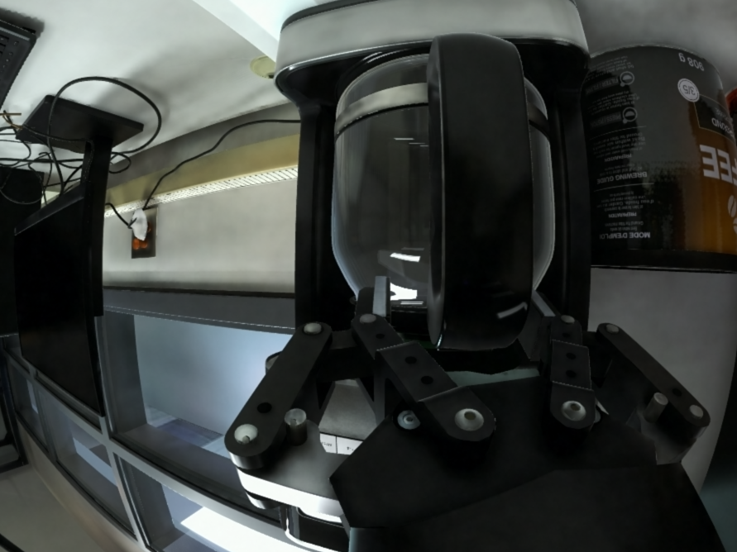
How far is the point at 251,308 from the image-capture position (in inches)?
24.22

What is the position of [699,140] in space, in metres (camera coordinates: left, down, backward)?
(-0.215, -0.093, -0.145)

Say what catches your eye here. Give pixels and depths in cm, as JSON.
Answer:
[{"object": "glass coffee carafe", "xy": [438, 130], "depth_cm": 15.9}, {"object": "computer monitor", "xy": [72, 245], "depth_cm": 38.7}]

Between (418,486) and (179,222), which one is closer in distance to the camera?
(418,486)

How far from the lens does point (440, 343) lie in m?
0.125

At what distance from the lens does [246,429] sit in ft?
0.237

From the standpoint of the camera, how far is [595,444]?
64mm

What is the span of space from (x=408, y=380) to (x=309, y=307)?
0.174 meters

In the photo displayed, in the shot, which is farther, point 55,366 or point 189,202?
point 189,202

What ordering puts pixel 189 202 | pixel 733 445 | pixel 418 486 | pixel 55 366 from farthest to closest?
pixel 189 202
pixel 55 366
pixel 733 445
pixel 418 486

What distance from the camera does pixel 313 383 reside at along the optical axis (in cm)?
9.9

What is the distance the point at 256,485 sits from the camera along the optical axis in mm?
71

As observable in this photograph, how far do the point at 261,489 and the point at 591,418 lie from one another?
7.9 centimetres

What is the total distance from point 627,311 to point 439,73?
0.369 metres

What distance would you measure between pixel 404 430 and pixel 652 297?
404mm

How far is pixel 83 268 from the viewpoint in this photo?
14.45 inches

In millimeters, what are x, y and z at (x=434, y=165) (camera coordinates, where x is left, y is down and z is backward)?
(-31, -53, -160)

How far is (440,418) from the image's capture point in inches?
2.66
